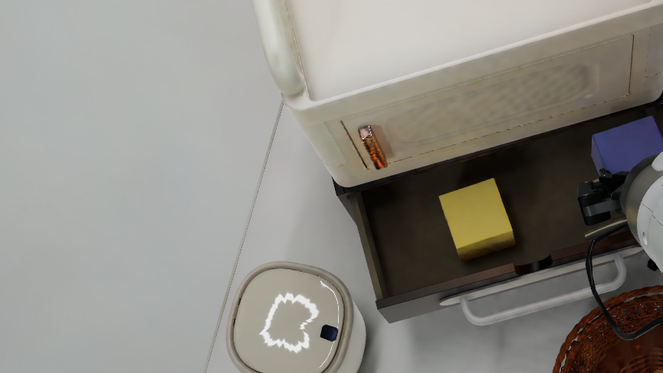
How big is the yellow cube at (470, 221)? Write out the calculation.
Actual span: about 6.0 cm
Endpoints: (449, 229), (505, 210)
Span in the image = sqrt((505 - 449)^2 + (229 - 210)^2) = 59 px
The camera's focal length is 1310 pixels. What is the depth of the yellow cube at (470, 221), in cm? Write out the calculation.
Depth = focal length * actual span / span in the image = 1310 * 6.0 / 59 = 133.2 cm
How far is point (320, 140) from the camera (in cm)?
120.3
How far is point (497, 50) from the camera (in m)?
1.098
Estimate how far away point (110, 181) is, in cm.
165.3
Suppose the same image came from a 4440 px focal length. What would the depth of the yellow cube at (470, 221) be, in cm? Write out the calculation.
Depth = focal length * actual span / span in the image = 4440 * 6.0 / 59 = 451.5 cm
